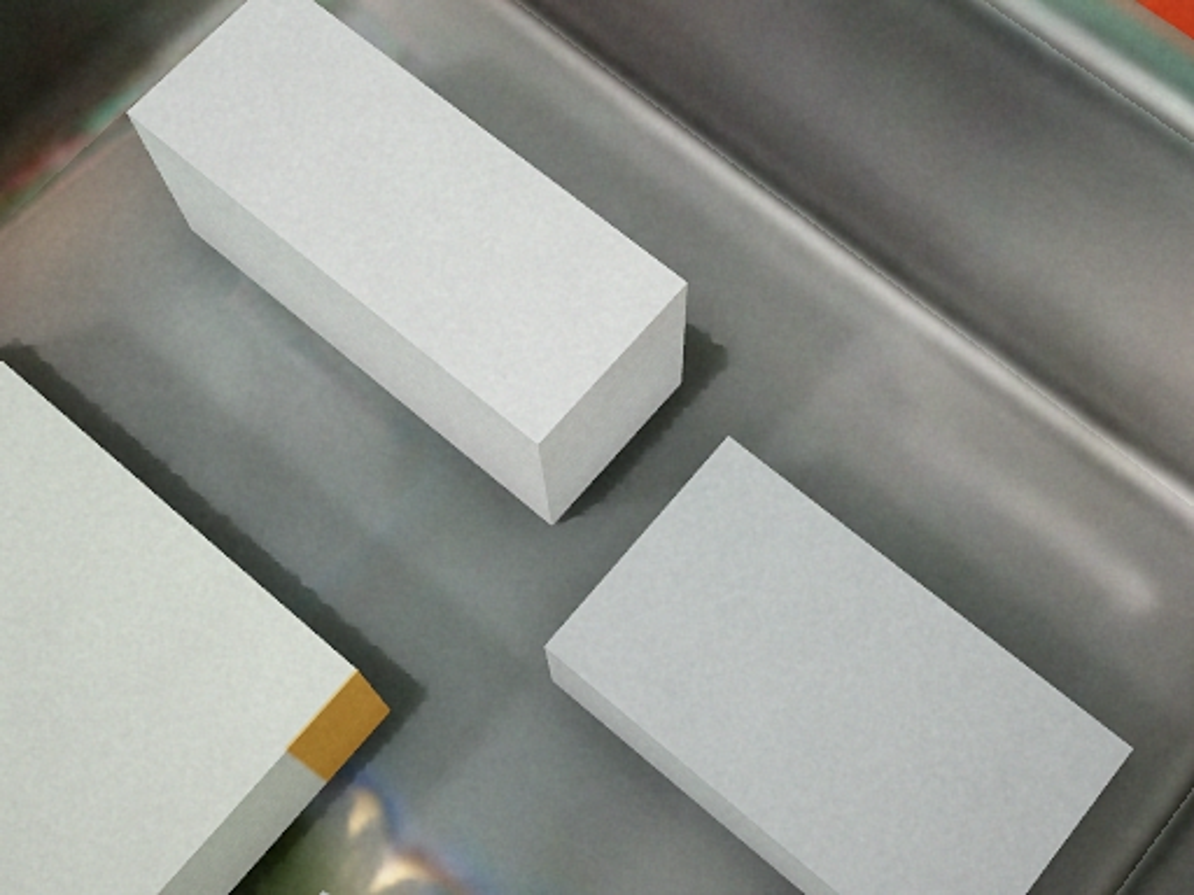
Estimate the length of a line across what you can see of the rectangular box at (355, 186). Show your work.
Actual span ≈ 10.0 cm
Edges: (191, 52), (643, 424)
Apparent span = √((643 − 191)² + (424 − 52)²) = 585 px
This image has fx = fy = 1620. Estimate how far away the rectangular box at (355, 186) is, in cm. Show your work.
Depth = focal length × actual span ÷ apparent span = 1620 × 10.0 ÷ 585 = 27.7 cm
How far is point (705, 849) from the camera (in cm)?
27.0
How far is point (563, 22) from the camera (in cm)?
32.5
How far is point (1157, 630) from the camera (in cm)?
28.0
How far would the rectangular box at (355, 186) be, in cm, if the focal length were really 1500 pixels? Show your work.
Depth = focal length × actual span ÷ apparent span = 1500 × 10.0 ÷ 585 = 25.6 cm
